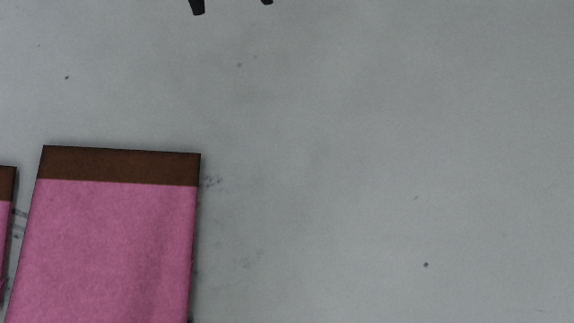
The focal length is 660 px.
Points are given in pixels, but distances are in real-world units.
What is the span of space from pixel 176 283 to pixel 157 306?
19 millimetres

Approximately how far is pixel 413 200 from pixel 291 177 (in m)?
0.087

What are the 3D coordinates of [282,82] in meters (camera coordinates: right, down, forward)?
(-0.003, -0.057, 0.478)

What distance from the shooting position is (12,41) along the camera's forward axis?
47.2cm

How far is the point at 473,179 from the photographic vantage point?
466 mm

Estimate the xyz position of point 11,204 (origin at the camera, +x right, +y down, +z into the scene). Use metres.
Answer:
(-0.182, 0.028, 0.435)

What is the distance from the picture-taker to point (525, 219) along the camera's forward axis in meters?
0.461

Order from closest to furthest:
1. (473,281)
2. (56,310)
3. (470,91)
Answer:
(56,310)
(473,281)
(470,91)

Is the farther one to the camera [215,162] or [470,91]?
[470,91]

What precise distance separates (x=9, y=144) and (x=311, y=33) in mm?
229

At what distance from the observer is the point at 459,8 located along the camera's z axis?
0.506 meters

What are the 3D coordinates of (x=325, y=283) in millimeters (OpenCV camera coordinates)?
(25, 81, 438)

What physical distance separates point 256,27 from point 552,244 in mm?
263

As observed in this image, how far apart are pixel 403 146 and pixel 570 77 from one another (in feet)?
0.470

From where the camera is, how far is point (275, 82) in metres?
0.477

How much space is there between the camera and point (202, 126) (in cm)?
46.4

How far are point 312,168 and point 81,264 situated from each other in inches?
6.58

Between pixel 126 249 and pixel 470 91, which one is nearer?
pixel 126 249

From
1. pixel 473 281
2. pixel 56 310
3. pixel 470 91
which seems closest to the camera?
pixel 56 310

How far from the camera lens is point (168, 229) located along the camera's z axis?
1.431 feet

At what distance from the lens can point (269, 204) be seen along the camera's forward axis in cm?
45.1

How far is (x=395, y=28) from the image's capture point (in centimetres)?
49.7
